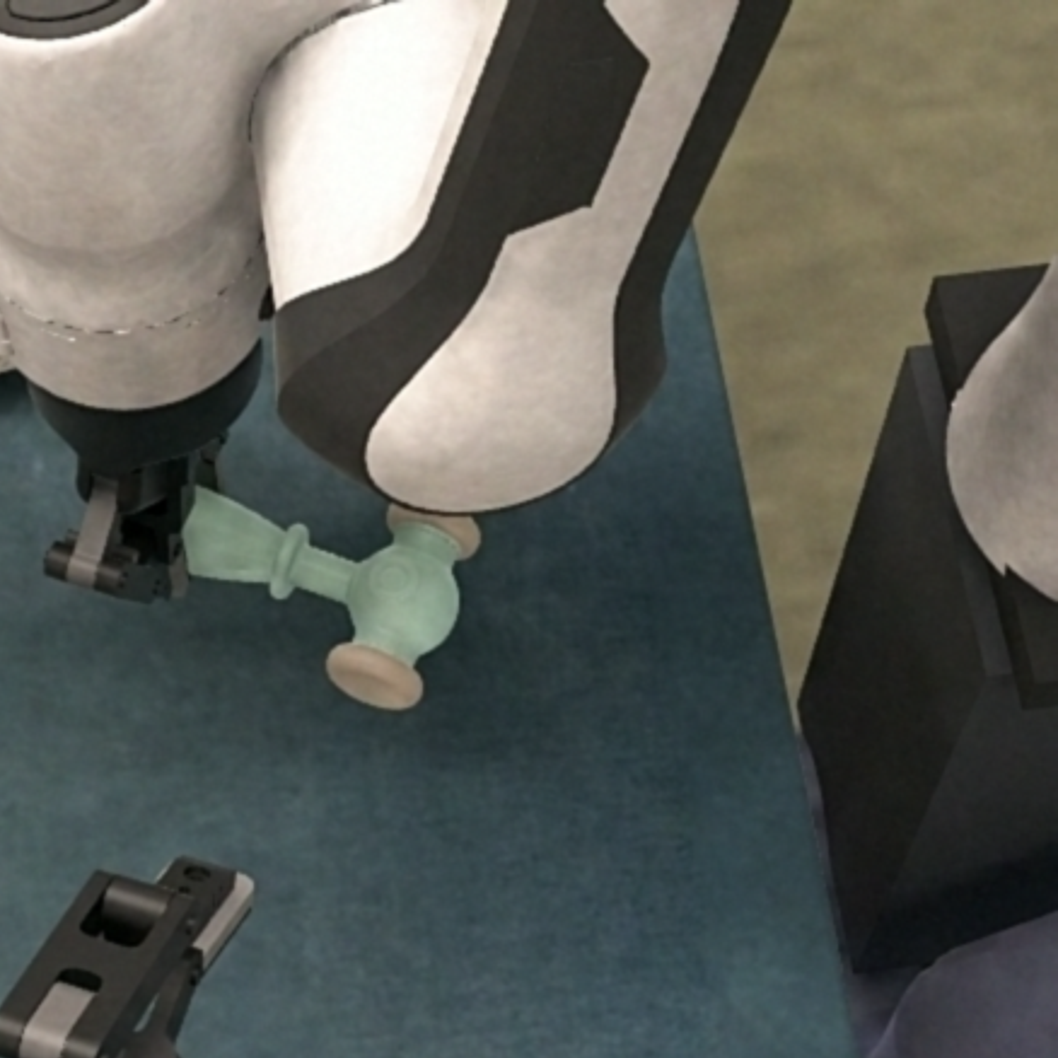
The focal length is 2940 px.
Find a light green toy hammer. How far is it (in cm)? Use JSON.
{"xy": [419, 580], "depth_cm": 99.7}
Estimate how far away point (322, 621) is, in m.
1.075
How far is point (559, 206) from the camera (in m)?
0.674
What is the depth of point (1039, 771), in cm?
117.1
